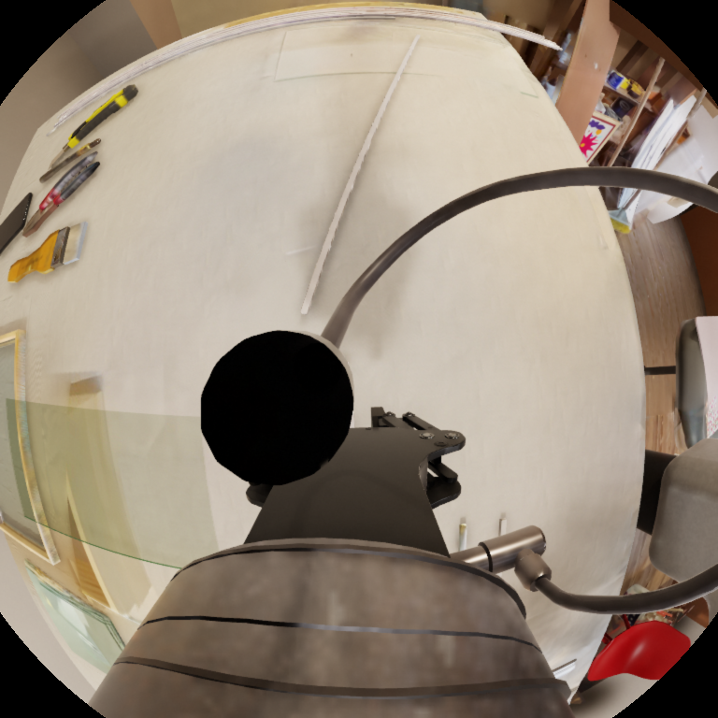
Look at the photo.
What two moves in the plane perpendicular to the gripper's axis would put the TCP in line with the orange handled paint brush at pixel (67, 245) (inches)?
left 13.5 and up 6.6
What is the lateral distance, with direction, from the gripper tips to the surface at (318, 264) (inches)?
left 1.1
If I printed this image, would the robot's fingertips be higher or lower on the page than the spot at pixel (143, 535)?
higher
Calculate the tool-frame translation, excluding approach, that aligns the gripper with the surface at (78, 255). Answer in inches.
left 12.4 and up 5.9
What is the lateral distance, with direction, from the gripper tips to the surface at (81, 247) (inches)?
left 12.4
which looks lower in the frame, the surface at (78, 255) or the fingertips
the fingertips
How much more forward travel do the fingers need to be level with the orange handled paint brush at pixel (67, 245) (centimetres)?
5.6
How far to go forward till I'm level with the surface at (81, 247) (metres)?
0.061
